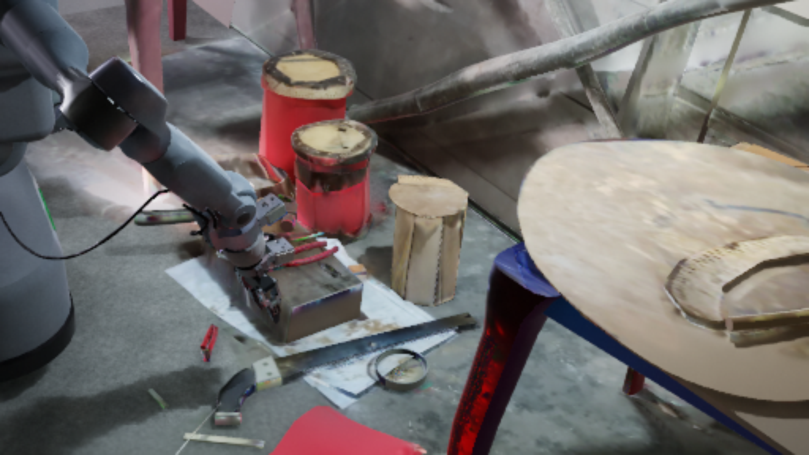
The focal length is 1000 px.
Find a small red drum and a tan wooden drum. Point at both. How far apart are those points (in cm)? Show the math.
Small red drum: pixel (323, 171), depth ≈ 224.0 cm
Tan wooden drum: pixel (425, 244), depth ≈ 210.0 cm
Gap across the image ≈ 27.7 cm
Depth gap = 224.0 - 210.0 = 14.0 cm
Distance = √(gap across the image² + depth gap²) = √(27.7² + 14.0²) = 31.0 cm
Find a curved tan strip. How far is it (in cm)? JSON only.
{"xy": [729, 264], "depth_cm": 133.6}
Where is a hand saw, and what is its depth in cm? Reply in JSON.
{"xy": [270, 370], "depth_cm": 193.3}
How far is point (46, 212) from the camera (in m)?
1.972
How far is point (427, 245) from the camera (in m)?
2.101
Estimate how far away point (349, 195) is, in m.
2.286
